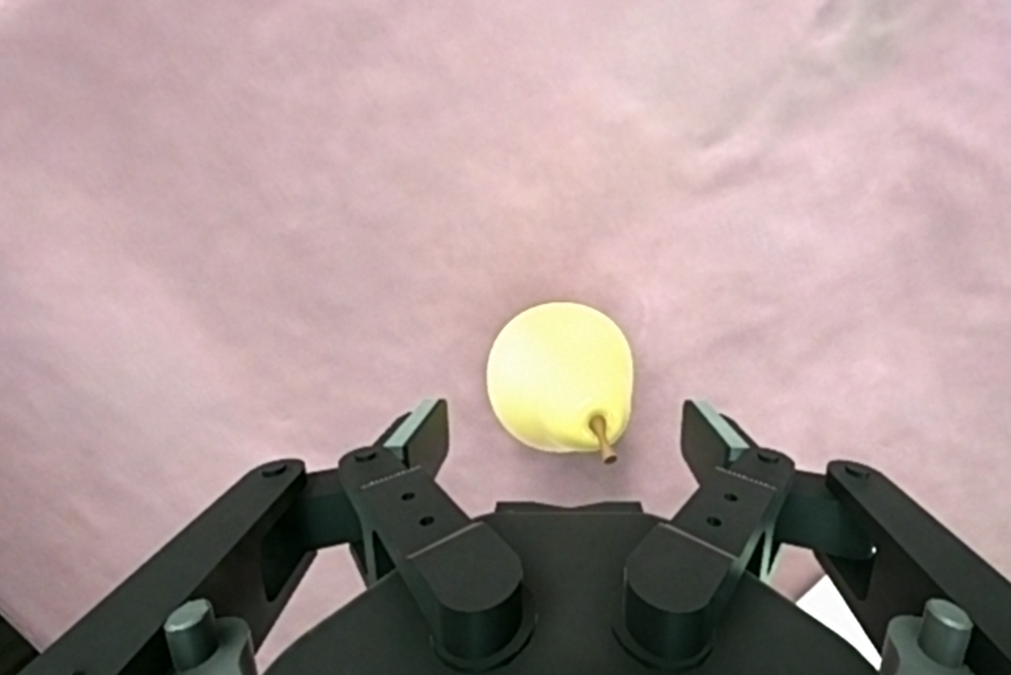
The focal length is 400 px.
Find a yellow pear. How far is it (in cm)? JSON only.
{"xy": [572, 348], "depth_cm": 16.2}
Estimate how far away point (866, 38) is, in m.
0.20
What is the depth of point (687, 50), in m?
0.20
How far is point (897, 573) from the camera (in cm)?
7.2
